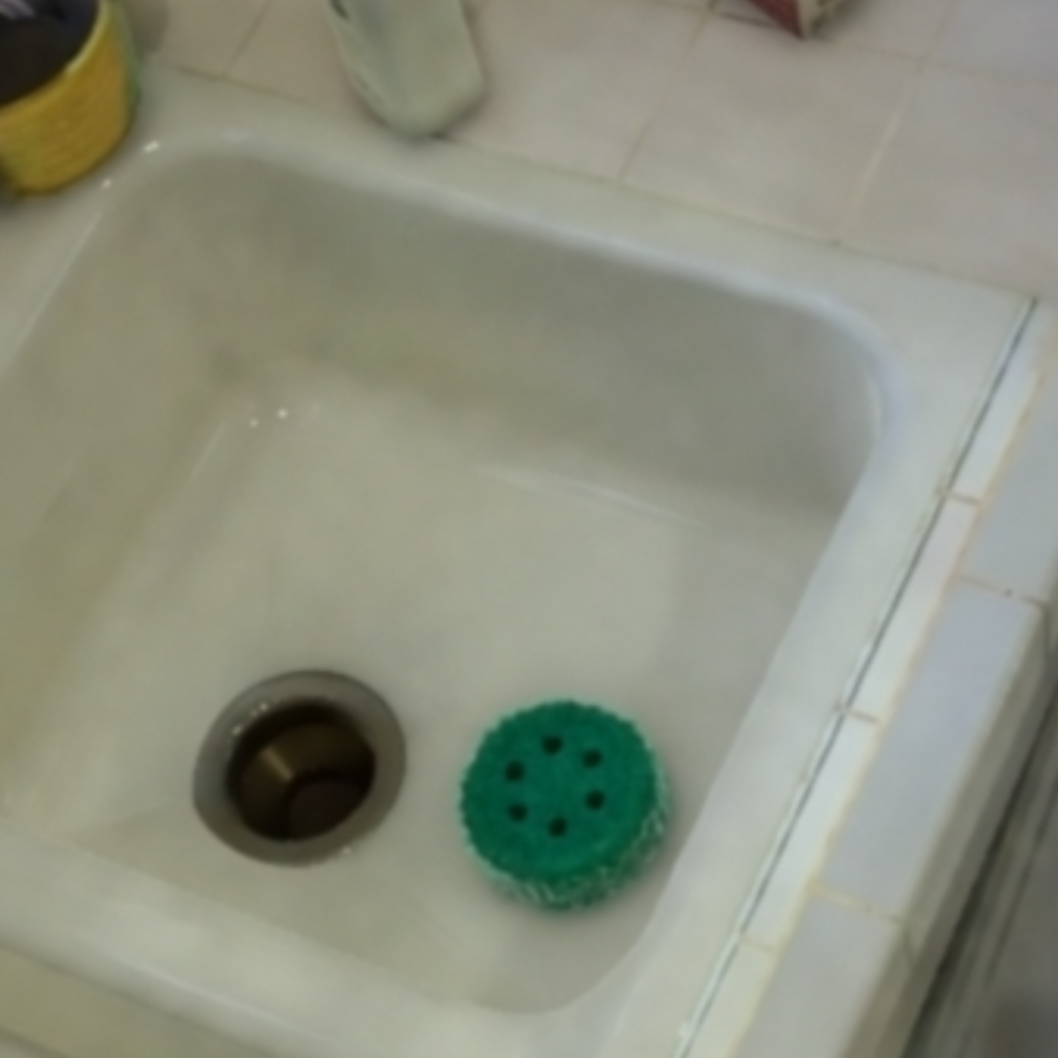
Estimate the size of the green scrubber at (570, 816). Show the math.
Physical size ≈ 10.4 cm
Opposite edges: (509, 714), (616, 892)
Size in pixels = √((616 - 509)² + (892 - 714)²) = 208 px
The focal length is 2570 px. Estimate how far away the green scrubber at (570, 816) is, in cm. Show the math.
Distance = focal length · physical size / size in pixels = 2570 · 10.4 / 208 = 128.5 cm
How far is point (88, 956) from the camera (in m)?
1.127
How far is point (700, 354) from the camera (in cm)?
125.3
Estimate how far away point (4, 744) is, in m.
1.343
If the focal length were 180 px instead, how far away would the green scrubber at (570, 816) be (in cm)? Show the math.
Distance = focal length · physical size / size in pixels = 180 · 10.4 / 208 = 9.0 cm
